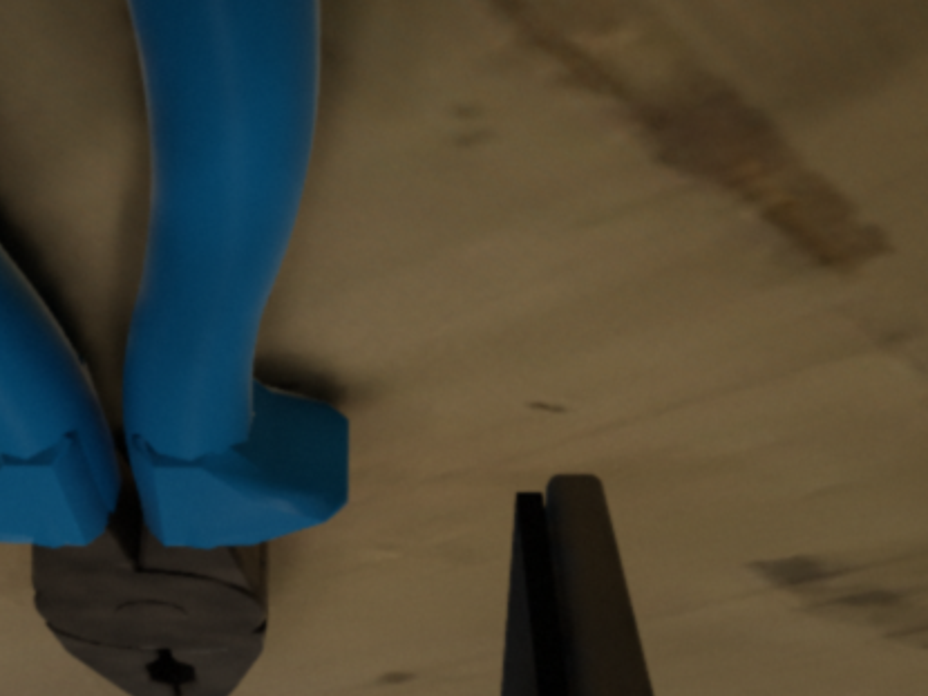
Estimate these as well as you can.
The surface at (278,151) is located 4 cm from the end effector's fingertips.
Measured at the fingertips, my distance to the surface at (441,681) is 17 cm.
Right now, the surface at (663,155) is 6 cm from the gripper tips.
